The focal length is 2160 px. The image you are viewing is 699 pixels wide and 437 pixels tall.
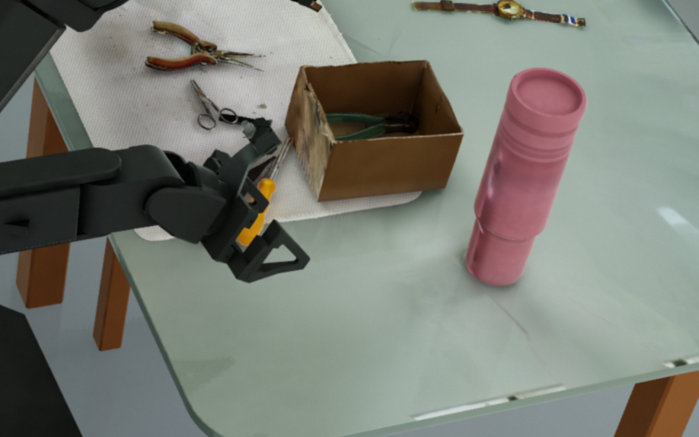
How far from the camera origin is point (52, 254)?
3.234 m

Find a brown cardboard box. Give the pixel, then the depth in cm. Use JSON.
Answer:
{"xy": [350, 91], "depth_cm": 254.4}

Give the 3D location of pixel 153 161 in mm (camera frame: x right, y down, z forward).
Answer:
(-190, -56, 2098)

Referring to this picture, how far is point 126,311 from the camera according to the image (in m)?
3.227

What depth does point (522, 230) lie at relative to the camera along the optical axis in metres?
2.347

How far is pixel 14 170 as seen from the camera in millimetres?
2032

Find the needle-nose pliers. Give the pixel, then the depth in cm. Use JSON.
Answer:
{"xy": [200, 46], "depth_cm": 261.0}

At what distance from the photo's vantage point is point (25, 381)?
287.0cm

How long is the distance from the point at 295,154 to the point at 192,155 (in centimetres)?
12.3

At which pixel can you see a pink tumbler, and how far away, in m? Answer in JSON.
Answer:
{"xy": [515, 186], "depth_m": 2.305}

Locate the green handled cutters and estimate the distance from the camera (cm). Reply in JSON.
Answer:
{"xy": [396, 122], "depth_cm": 255.3}

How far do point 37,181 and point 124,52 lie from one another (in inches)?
23.38

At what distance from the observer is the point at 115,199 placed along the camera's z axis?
206.8 centimetres

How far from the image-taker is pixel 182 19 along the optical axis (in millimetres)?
2658

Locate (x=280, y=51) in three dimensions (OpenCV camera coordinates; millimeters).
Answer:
(-84, -204, 2647)

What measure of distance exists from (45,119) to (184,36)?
49.0cm

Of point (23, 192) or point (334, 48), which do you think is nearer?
point (23, 192)

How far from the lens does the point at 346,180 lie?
2450 mm

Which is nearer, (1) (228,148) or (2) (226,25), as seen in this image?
(1) (228,148)

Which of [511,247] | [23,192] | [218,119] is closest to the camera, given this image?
[23,192]

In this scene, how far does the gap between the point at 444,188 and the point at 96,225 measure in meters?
0.565

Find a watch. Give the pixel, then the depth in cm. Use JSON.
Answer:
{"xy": [508, 4], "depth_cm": 278.7}

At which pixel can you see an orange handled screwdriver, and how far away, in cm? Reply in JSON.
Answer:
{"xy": [263, 185], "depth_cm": 244.0}
